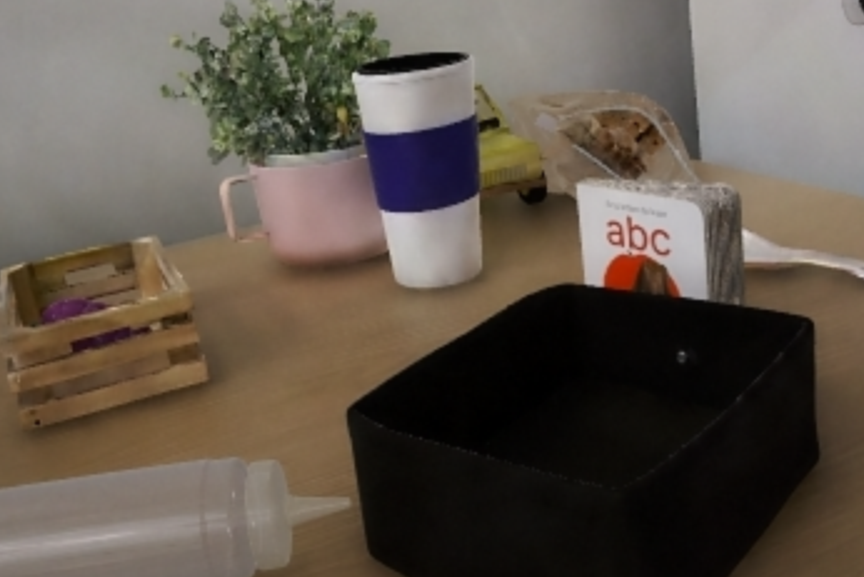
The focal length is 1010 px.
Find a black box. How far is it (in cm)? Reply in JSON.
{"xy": [553, 525], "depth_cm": 34.5}
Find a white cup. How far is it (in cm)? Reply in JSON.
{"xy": [433, 103], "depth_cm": 69.4}
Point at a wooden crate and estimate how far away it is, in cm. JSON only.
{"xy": [141, 378], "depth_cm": 60.6}
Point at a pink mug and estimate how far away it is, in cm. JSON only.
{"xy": [300, 216], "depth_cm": 79.8}
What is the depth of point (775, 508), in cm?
41.5
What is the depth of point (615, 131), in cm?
88.4
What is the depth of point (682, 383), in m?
0.50
